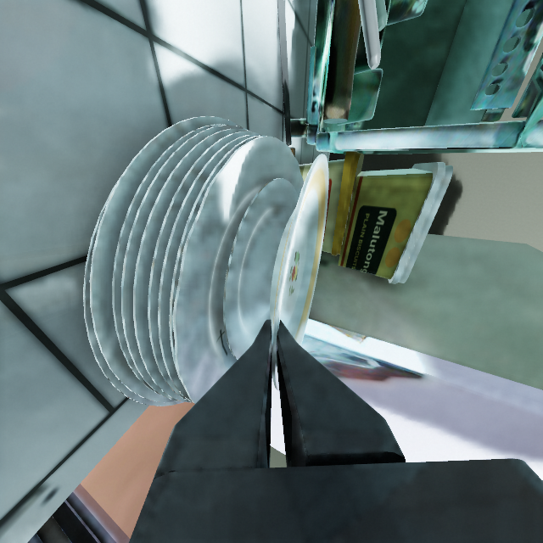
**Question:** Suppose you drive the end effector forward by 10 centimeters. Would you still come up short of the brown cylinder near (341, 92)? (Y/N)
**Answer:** Y.

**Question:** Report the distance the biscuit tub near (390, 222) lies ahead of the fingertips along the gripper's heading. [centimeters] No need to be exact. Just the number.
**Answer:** 23

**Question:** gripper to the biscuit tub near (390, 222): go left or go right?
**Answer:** right

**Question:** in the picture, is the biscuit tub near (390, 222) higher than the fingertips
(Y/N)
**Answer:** Y.

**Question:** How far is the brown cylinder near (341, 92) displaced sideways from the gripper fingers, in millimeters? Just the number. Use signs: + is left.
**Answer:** -103

